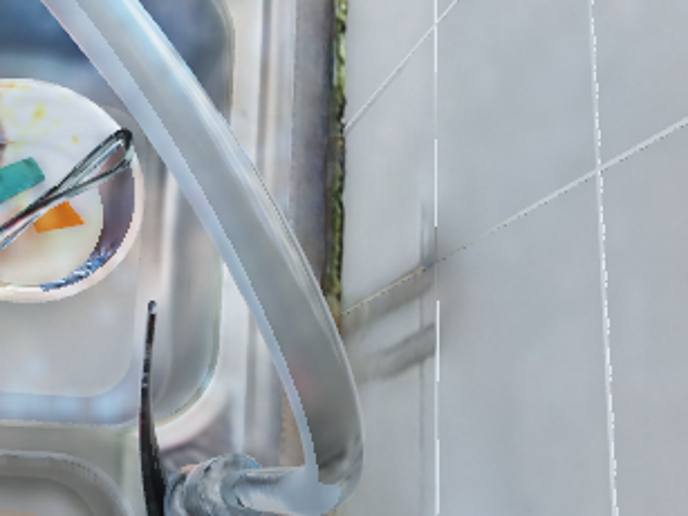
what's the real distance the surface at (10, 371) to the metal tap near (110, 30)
Taking depth into account, the surface at (10, 371) and the metal tap near (110, 30) are 21 in apart.
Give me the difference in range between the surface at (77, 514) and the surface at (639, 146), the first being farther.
Depth-wise, the surface at (77, 514) exceeds the surface at (639, 146) by 12 in.
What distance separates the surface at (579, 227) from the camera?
The surface at (579, 227) appears at a camera distance of 13 in.
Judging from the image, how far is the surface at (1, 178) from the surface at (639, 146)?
The segment joining the surface at (1, 178) and the surface at (639, 146) has a length of 22 in.
